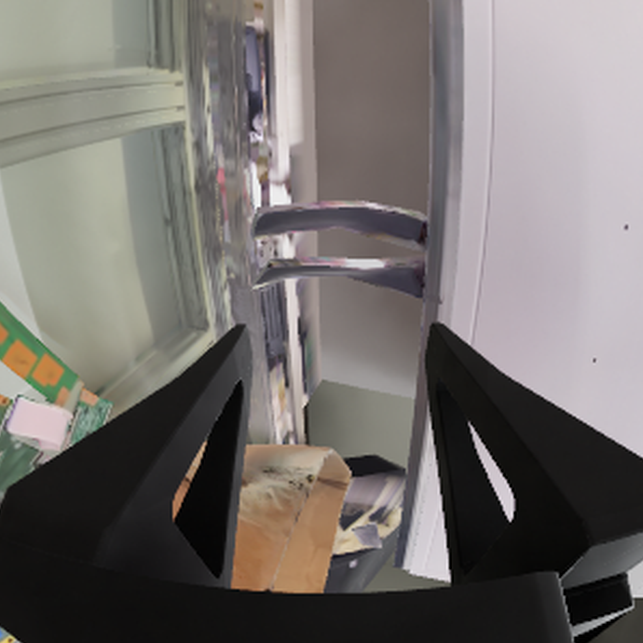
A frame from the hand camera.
How long is a straight line from the fingertips to the green board at (44, 372)? Answer in cm.
Answer:
29.3 cm
How far is the spot at (486, 59) from my fingertips? Answer in cm.
Answer:
33.0 cm
Lateral shift needed to align the end effector with the spot at (253, 585)? Answer in cm.
Answer:
5.9 cm to the left
In gripper-forward terms, how far away is the spot at (253, 585) from the tips? Answer in cm.
Answer:
0.5 cm
